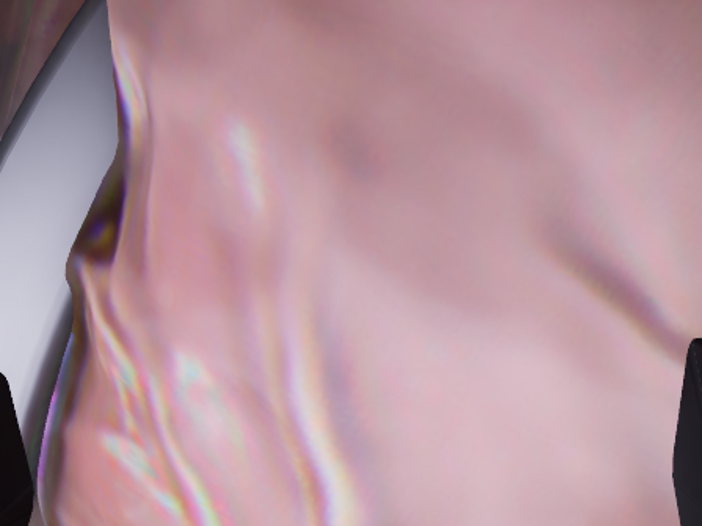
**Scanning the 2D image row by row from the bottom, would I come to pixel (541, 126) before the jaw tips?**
No.

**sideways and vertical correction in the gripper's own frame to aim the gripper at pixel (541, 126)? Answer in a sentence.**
You'd move 0.7 inches right and 0.7 inches up.

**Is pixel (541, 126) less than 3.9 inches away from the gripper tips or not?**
Yes

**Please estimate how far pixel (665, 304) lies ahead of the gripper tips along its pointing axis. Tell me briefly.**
1.1 inches forward.

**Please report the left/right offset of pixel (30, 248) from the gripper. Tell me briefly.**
Approximately 1.8 inches left.

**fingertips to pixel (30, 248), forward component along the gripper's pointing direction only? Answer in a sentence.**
I'd say 1.9 inches.

